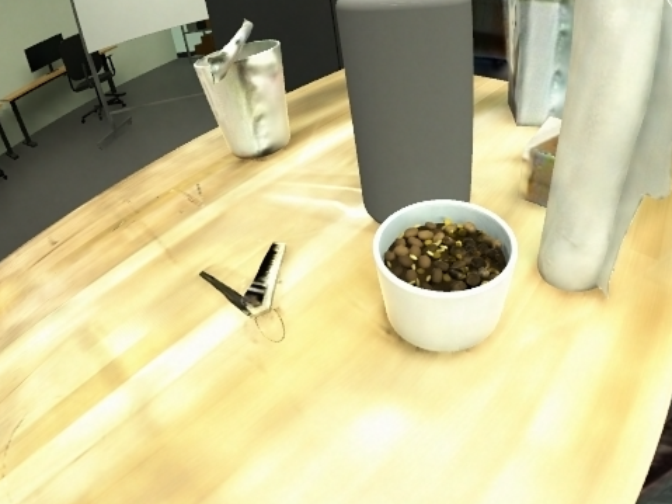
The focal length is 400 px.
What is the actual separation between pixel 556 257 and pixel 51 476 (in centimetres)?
35.8

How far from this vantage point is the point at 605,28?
0.442 ft

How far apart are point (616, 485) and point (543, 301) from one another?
130 mm

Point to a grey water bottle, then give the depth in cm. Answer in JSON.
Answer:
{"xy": [397, 80], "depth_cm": 22.5}

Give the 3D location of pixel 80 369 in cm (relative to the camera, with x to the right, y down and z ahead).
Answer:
(-19.1, 9.1, 25.1)

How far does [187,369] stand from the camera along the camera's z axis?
0.803 ft

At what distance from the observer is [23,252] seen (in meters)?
0.39

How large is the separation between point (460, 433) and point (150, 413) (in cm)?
18.4

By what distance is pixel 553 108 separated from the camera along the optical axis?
39.8cm

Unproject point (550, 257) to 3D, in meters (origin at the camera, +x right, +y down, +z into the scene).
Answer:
(0.140, 0.005, 0.236)

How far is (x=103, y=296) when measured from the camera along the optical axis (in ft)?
1.01

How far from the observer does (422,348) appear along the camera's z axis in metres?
0.23

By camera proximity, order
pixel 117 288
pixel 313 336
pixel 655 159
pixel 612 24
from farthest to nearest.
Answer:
pixel 117 288
pixel 313 336
pixel 655 159
pixel 612 24

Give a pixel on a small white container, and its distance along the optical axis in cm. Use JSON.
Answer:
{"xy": [467, 316], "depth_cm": 19.9}

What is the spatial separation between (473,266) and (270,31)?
0.95m

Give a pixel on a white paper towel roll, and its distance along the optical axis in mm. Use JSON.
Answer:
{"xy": [612, 100], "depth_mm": 152}

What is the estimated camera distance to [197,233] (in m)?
0.36

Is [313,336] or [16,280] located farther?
[16,280]

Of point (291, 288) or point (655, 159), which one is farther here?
point (291, 288)

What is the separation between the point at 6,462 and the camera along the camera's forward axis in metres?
0.19
